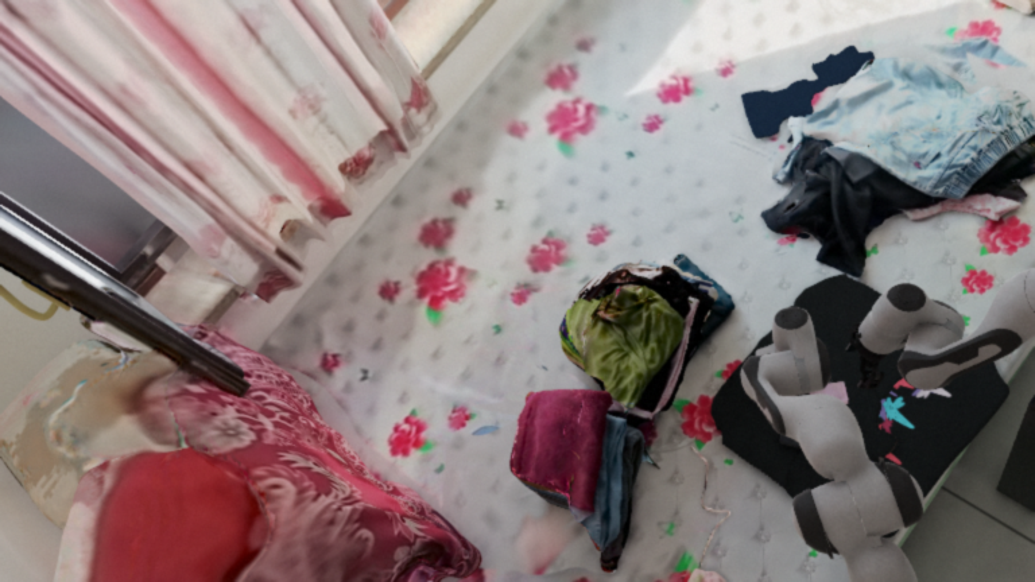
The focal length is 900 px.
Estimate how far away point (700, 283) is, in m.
2.364
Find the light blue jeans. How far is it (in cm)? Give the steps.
Position in the image: (900, 130)
Endpoints: (832, 99), (1007, 153)
Size in the image = sqrt((1007 - 832)^2 + (153 - 99)^2) = 183 px
Real size: about 48.0 cm
Distance = focal length * real size / size in the image = 900 * 48.0 / 183 = 236.1 cm
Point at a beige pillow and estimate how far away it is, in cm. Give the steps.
Position in the image: (119, 407)
Endpoints: (33, 501), (161, 342)
Size in the image = sqrt((161 - 33)^2 + (501 - 342)^2) = 204 px
Real size: about 44.7 cm
Distance = focal length * real size / size in the image = 900 * 44.7 / 204 = 197.2 cm
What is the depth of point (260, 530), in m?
2.003
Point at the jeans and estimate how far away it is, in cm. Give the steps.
Position in the image: (608, 499)
Endpoints: (595, 546), (625, 419)
Size in the image = sqrt((625 - 595)^2 + (546 - 419)^2) = 130 px
Real size: about 30.9 cm
Distance = focal length * real size / size in the image = 900 * 30.9 / 130 = 213.9 cm
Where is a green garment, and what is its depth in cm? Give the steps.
Position in the image: (623, 330)
Endpoints: (567, 312), (672, 354)
Size in the image = sqrt((672 - 567)^2 + (354 - 312)^2) = 113 px
Real size: about 30.4 cm
Distance = focal length * real size / size in the image = 900 * 30.4 / 113 = 242.1 cm
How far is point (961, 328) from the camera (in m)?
1.809
